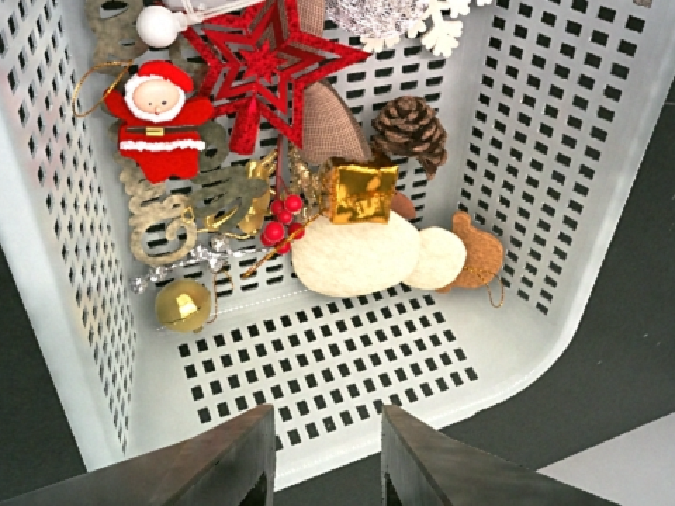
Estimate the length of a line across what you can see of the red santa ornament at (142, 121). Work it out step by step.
Physical size ≈ 4.5 cm
Edge pixels: (118, 149), (186, 73)
Apparent size = sqrt((186 - 118)^2 + (149 - 73)^2) = 102 px
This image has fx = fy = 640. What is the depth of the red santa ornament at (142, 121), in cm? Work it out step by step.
Distance = focal length * physical size / apparent size = 640 * 4.5 / 102 = 28.2 cm
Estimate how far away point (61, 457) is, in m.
0.412
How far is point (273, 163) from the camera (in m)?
0.329
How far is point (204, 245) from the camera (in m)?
0.346
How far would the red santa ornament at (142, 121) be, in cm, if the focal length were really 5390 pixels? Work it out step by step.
Distance = focal length * physical size / apparent size = 5390 * 4.5 / 102 = 237.8 cm
